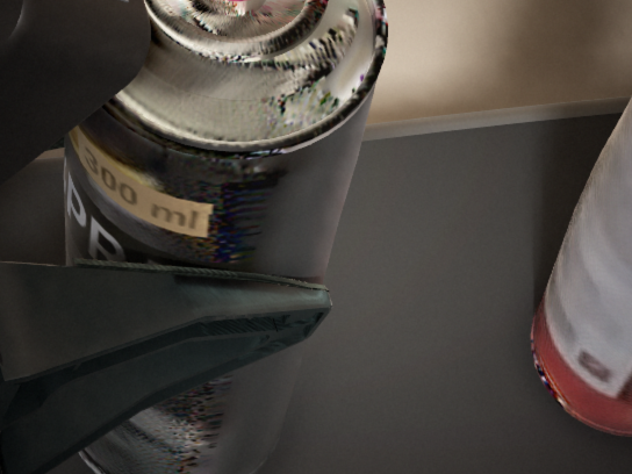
How far does the camera sit from the point at <212, 365>?
=> 13.5 inches
Which object has the greater depth, the point at <611, 385> or the point at <248, 83>?
=> The point at <611, 385>
How far is the point at <173, 323> from me, looking through this camera?
=> 12.3 inches
Quick one: the point at <322, 170> or the point at <275, 396>, which is farther out from the camera?
=> The point at <275, 396>
From this vantage point, how far off is the point at <623, 185>?
=> 14.6 inches
